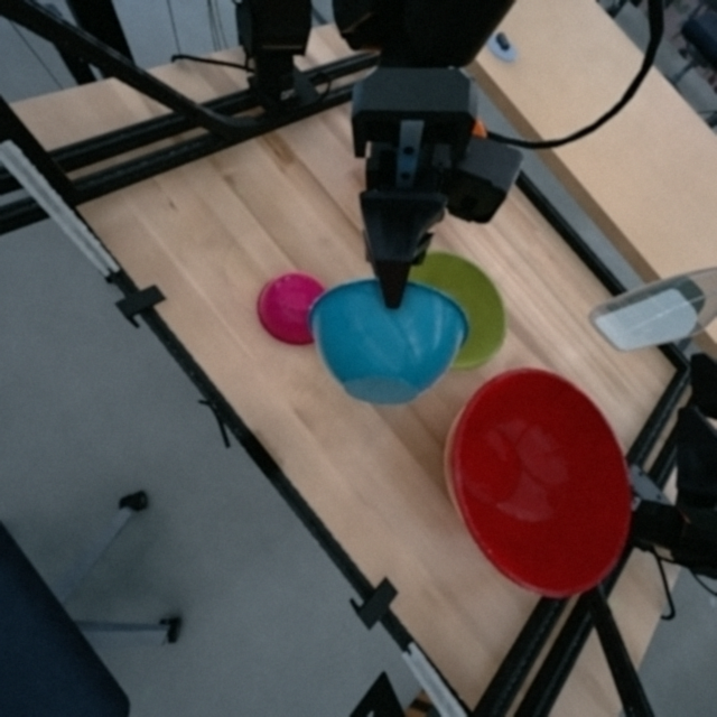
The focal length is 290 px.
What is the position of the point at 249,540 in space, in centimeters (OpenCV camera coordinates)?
(-40.9, 68.1, 109.1)

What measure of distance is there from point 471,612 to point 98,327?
4.821 feet

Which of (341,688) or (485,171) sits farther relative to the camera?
(341,688)

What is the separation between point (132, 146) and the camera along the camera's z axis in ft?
1.435

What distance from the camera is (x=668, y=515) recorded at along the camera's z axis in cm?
40.5

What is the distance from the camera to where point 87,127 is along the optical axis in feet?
1.426

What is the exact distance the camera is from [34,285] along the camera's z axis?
1128 millimetres

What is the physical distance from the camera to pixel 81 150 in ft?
1.321

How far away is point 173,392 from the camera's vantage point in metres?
1.153

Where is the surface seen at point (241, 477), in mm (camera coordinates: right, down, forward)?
(-456, 465, 1137)

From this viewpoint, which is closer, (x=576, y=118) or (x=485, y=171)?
(x=485, y=171)

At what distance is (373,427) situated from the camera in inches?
16.81

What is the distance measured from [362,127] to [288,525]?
4.202 ft

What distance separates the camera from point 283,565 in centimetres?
109.9

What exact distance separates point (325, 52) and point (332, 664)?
180.1 cm

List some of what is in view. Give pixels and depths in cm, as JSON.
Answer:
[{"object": "blue bowl", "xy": [378, 346], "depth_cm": 22.7}, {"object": "red bowl", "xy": [527, 495], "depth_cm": 44.5}]

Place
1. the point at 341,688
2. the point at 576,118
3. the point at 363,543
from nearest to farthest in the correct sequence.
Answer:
the point at 363,543
the point at 576,118
the point at 341,688

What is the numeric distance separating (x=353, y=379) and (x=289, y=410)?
19.1 centimetres
